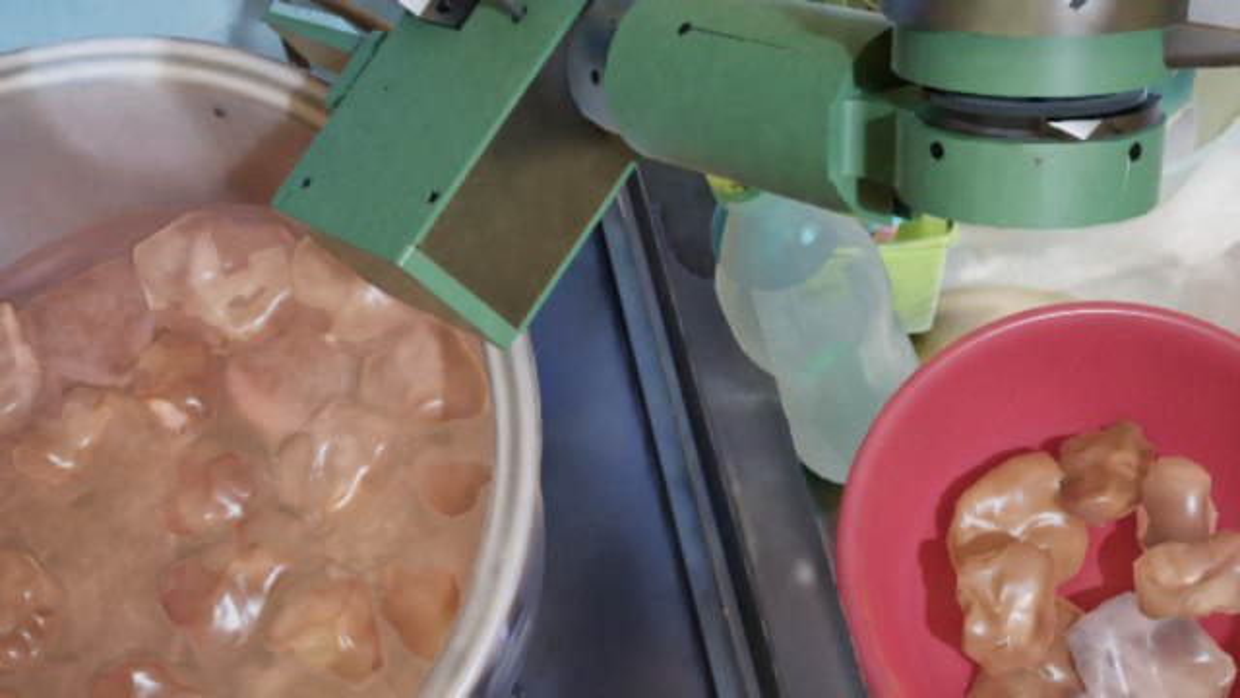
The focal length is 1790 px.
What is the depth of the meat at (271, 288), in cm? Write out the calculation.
Actual span ≈ 11.5 cm
Edges: (133, 266), (416, 312)
Span in pixels = √((416 − 133)² + (312 − 266)²) = 287 px
Depth = focal length × actual span ÷ span in pixels = 1790 × 11.5 ÷ 287 = 71.7 cm
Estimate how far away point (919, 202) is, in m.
0.342
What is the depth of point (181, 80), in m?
0.615
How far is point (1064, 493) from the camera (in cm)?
71.0
